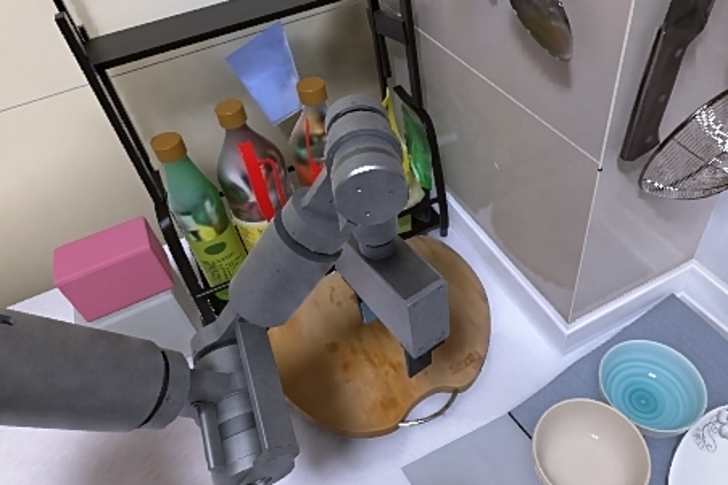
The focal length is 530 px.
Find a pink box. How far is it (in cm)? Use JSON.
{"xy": [119, 255], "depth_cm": 66.0}
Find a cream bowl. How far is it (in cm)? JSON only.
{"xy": [604, 456], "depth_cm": 63.5}
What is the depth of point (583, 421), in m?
0.654
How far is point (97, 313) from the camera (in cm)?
69.0
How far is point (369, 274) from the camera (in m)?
0.501
